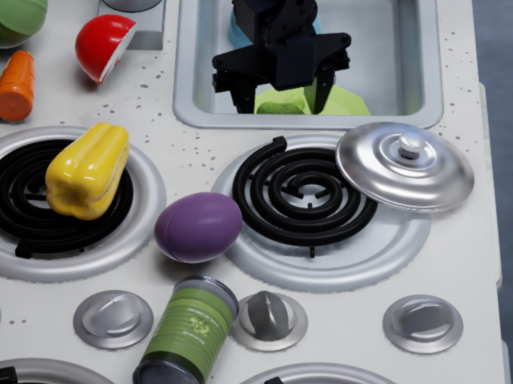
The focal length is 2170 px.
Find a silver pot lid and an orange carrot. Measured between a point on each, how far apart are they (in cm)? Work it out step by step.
Silver pot lid: pixel (427, 173), depth ≈ 146.9 cm
Orange carrot: pixel (12, 103), depth ≈ 153.0 cm
Gap across the image ≈ 29.2 cm
Depth gap = 153.0 - 146.9 = 6.1 cm
Straight-line distance = sqrt(gap across the image^2 + depth gap^2) = sqrt(29.2^2 + 6.1^2) = 29.8 cm
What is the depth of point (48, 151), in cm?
150.0
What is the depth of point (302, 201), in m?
1.48
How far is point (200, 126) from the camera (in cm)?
153.6
